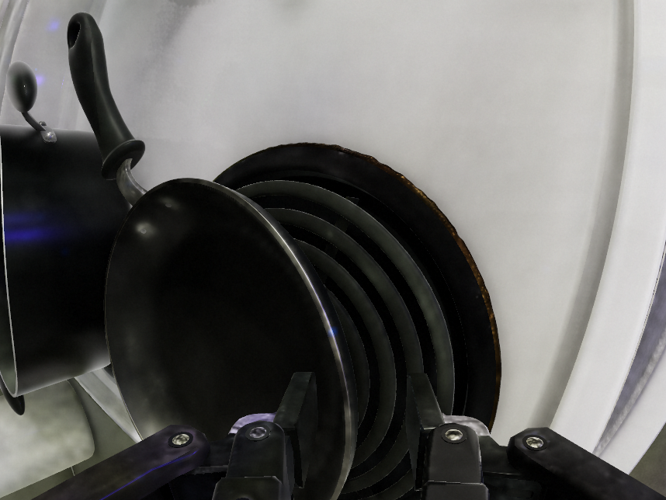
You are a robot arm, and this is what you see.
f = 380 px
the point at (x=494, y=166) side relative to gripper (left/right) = right
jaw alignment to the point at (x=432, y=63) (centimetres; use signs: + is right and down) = [3.2, -13.4]
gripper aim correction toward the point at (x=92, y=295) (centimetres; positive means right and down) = [-18.7, -1.8]
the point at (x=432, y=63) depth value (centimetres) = 14.9
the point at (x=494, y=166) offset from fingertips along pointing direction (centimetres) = 3.6
